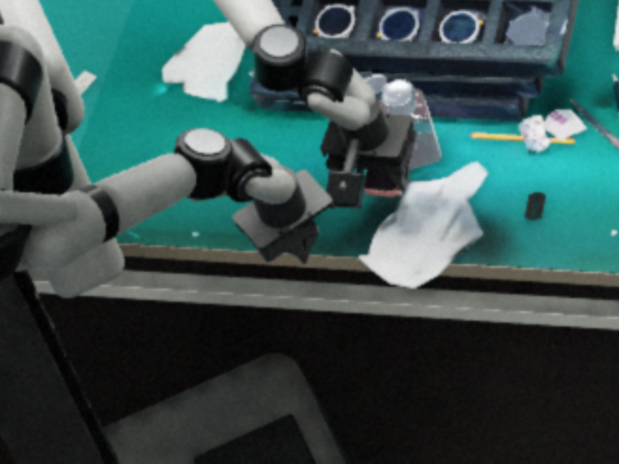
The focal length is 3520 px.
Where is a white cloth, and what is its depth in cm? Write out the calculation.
Position in the image: (419, 257)
Edges: (379, 275), (484, 169)
Apparent size = sqrt((484 - 379)**2 + (275 - 169)**2) = 149 px
True size ~ 19.5 cm
Distance = focal length * true size / apparent size = 3520 * 19.5 / 149 = 460.7 cm
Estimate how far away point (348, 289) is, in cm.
499.3
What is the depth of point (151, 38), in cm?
464.7
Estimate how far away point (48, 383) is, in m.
4.42
